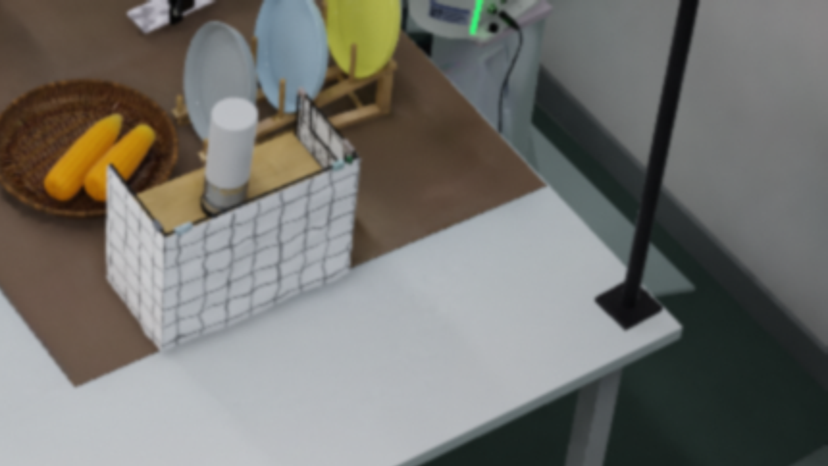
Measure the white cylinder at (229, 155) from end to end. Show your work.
True size ~ 12.8 cm
Edges: (226, 188), (236, 98)
Size in pixels = sqrt((236 - 226)**2 + (188 - 98)**2) = 91 px
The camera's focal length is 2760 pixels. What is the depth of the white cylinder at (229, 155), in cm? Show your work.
Distance from the camera = focal length * true size / size in pixels = 2760 * 12.8 / 91 = 388.2 cm
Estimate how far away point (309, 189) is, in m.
3.750
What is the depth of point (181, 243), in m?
3.683
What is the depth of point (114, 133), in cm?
406.6
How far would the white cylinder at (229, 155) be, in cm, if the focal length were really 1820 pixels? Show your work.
Distance from the camera = focal length * true size / size in pixels = 1820 * 12.8 / 91 = 256.0 cm
